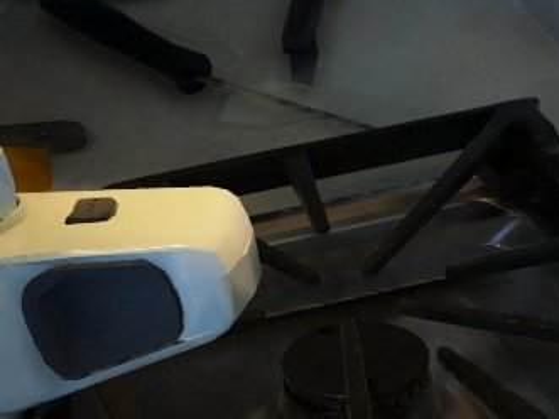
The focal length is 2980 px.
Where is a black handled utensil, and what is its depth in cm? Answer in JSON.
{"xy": [196, 73], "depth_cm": 155.7}
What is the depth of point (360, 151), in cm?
142.1
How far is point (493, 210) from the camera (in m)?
1.45
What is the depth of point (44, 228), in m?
0.63
